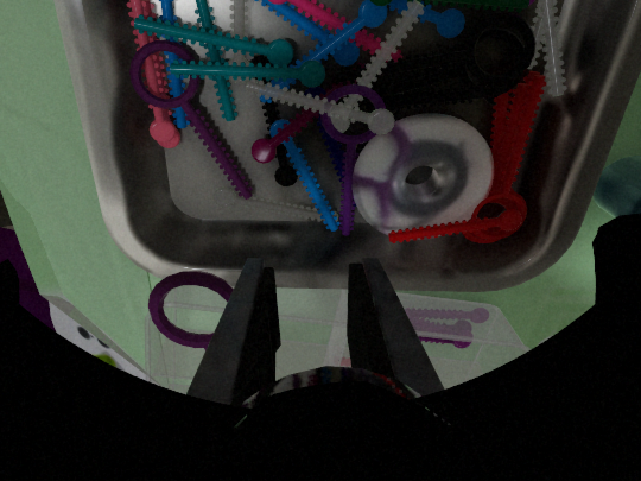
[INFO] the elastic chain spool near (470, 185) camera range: 20.0 centimeters
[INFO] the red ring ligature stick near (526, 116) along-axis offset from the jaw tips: 9.3 centimeters
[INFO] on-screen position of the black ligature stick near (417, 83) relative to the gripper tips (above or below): above
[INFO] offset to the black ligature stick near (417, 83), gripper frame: right by 4.4 centimeters, then up by 4.6 centimeters, then forward by 9.6 centimeters
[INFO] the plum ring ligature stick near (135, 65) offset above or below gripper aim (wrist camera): up by 5.3 centimeters
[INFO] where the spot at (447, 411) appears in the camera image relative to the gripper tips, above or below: below
